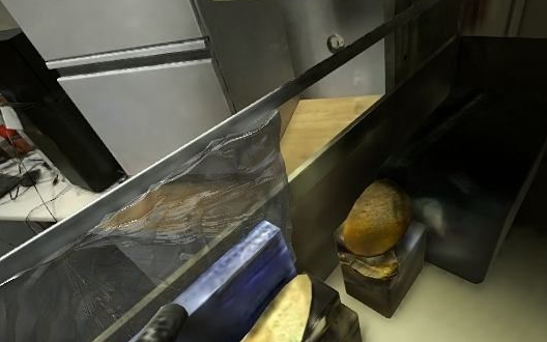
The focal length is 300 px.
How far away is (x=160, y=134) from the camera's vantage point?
772mm

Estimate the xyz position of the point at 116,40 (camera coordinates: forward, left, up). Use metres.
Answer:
(0.654, 0.287, 0.241)

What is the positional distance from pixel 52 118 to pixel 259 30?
82.5 centimetres

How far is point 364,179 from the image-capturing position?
36.2 centimetres

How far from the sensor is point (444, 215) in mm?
281

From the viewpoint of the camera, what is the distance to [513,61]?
40.1cm

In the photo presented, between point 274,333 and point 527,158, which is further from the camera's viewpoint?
point 527,158

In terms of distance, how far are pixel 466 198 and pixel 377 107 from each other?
0.448ft

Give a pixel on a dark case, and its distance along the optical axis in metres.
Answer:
(485, 163), 0.284 metres

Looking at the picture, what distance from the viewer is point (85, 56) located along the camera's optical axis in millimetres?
704

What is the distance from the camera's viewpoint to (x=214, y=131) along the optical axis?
0.202 meters

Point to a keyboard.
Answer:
[13, 181]

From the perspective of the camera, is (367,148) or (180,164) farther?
(367,148)

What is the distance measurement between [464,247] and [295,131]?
72.3 centimetres

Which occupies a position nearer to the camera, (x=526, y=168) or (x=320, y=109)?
(x=526, y=168)

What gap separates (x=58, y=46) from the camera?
2.307 ft

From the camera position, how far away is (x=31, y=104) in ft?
3.767

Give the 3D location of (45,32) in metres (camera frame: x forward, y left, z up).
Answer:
(0.692, 0.432, 0.262)

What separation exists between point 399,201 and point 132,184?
225 millimetres
